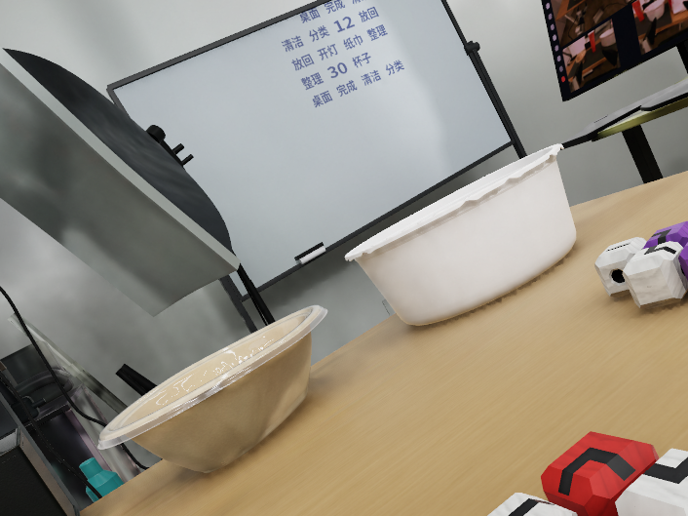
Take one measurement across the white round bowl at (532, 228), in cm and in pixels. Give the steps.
Actual size ≈ 18.9 cm
Edges: (382, 294), (566, 197)
Size in the image = sqrt((566 - 382)^2 + (294 - 197)^2) = 208 px
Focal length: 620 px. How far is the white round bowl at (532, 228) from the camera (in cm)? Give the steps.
Depth = focal length * actual size / size in the image = 620 * 18.9 / 208 = 56.3 cm
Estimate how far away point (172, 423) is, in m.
0.444
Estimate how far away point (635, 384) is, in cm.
27.4
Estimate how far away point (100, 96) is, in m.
1.601
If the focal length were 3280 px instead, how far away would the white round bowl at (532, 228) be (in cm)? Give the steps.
Depth = focal length * actual size / size in the image = 3280 * 18.9 / 208 = 298.0 cm
